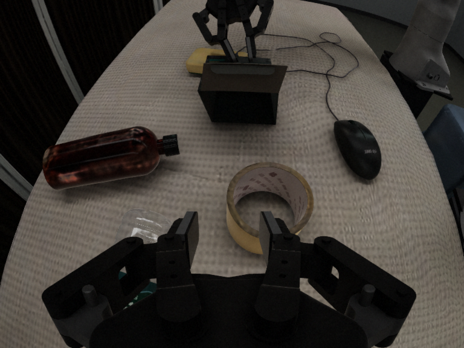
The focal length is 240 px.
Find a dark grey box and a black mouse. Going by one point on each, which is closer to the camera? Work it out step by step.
Dark grey box: at (255, 101), depth ≈ 39.7 cm
Black mouse: at (357, 157), depth ≈ 29.9 cm
Compare the depths: 29.9 < 39.7
Closer: black mouse
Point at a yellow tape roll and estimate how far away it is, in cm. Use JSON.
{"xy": [273, 180], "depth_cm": 27.8}
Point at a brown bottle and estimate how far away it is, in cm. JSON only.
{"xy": [118, 155], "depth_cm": 26.2}
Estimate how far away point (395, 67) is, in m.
0.511
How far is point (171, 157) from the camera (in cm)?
33.4
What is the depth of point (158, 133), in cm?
36.0
